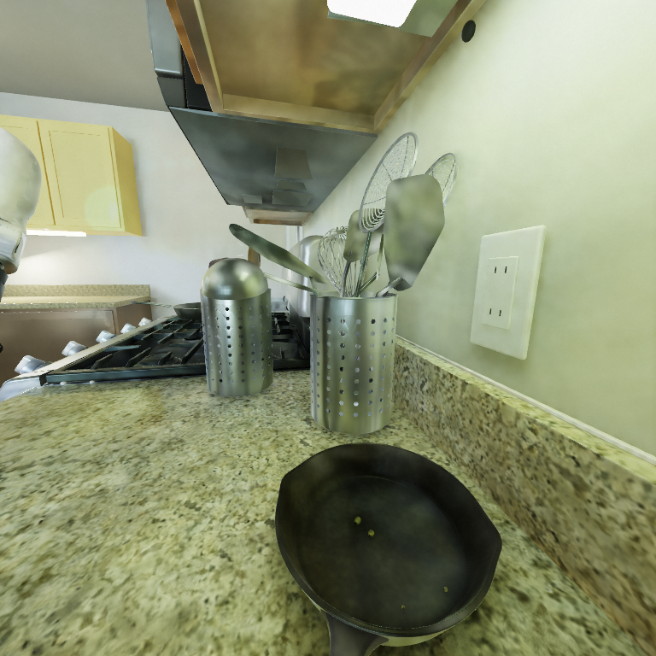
Work out how far the silver ladle at x=247, y=281 is from the silver utensil holder at x=234, y=387. Tell me briefly.
About 0.222 m apart.
What is the range offset of the silver utensil holder at x=234, y=387 behind the silver ladle at x=247, y=281? Tell me briefly.
Estimated 0.148 m.
Depth estimate for the steel turner at x=404, y=253, please. Tell me briefly.
Around 0.290 m.
Give the depth of pixel x=169, y=422 relative to the camera. Tell me briefly.
Roughly 0.388 m.
From where the camera sits, does pixel x=217, y=452 lie nearer than pixel x=319, y=582?
No.
How far does the camera sit from the silver wire strainer at x=416, y=151? Answer in a sentence.
It's 0.259 m away.
Find the depth of the black frying pan at x=422, y=550. Answer in a sentence.
The camera is 0.206 m from the black frying pan at x=422, y=550.
From this vantage point, how far off is pixel x=638, y=558? Answer in a sentence.
The camera is 0.155 m from pixel x=638, y=558.
